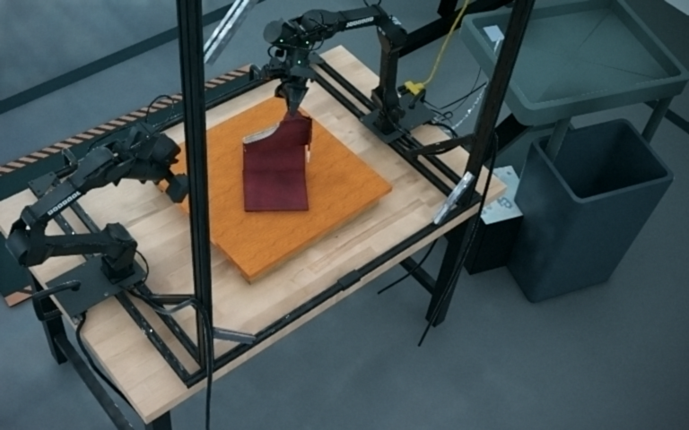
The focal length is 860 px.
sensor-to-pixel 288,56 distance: 2.12 m
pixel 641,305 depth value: 3.22 m
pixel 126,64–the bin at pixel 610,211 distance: 2.17 m
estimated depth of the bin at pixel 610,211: 2.83 m
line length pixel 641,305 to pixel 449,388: 0.85 m
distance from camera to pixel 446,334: 3.05 m
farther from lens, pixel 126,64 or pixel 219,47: pixel 126,64
